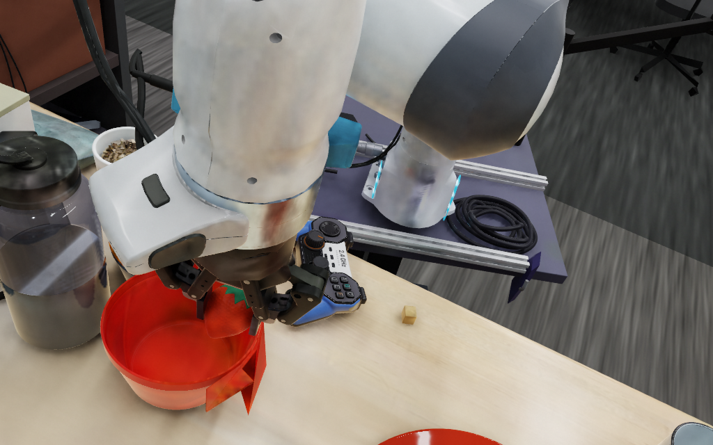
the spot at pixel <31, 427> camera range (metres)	0.518
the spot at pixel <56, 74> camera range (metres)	1.245
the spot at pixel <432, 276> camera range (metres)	2.170
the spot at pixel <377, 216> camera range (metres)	1.156
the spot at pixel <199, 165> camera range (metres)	0.301
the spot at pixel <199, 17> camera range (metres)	0.235
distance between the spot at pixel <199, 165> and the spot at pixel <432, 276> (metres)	1.918
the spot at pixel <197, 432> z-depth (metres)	0.545
